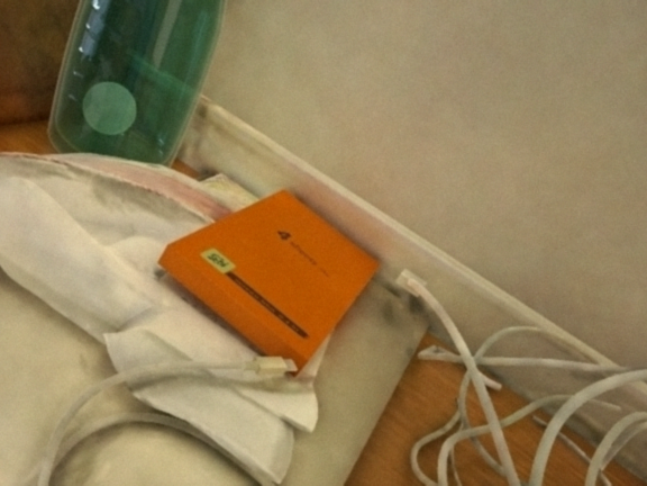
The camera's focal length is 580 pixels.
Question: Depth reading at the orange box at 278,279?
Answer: 0.338 m

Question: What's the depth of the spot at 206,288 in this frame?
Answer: 0.301 m

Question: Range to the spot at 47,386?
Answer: 0.234 m

